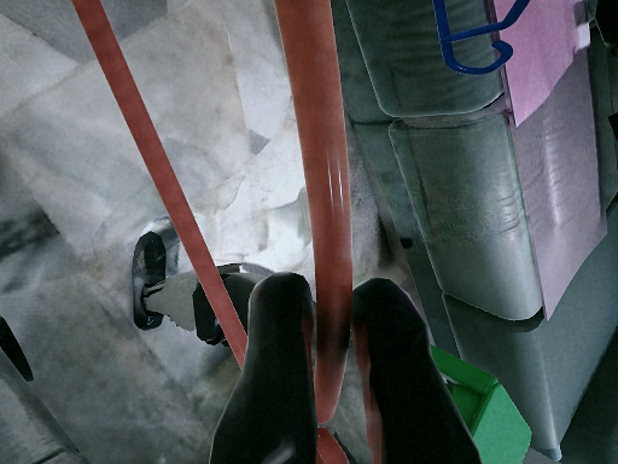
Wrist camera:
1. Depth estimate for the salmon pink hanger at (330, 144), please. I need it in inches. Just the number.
2.8
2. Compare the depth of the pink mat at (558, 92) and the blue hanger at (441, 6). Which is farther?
pink mat
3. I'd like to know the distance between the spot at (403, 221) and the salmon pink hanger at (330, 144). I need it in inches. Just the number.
45.4
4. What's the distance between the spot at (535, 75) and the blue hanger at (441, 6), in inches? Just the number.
26.1
